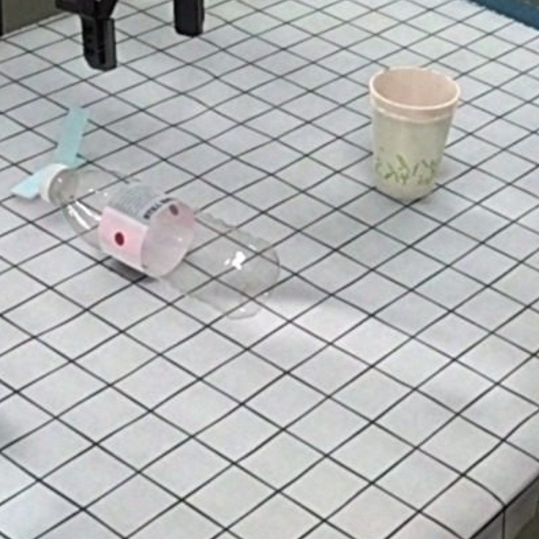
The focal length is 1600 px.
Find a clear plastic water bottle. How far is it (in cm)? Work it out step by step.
Pixel: (172, 236)
Endpoints: (144, 272), (180, 200)
Apparent size = sqrt((180 - 144)^2 + (272 - 200)^2) = 80 px
Real size: about 5.9 cm
Distance = focal length * real size / apparent size = 1600 * 5.9 / 80 = 118.0 cm
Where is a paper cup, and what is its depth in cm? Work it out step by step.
Pixel: (400, 100)
Endpoints: (403, 198), (416, 68)
Apparent size = sqrt((416 - 403)^2 + (198 - 68)^2) = 131 px
Real size: about 10.9 cm
Distance = focal length * real size / apparent size = 1600 * 10.9 / 131 = 133.1 cm
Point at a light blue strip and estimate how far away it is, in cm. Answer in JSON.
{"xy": [81, 118], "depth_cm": 131.2}
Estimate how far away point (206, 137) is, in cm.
138.5
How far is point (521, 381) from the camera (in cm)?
112.0
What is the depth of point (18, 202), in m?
1.266
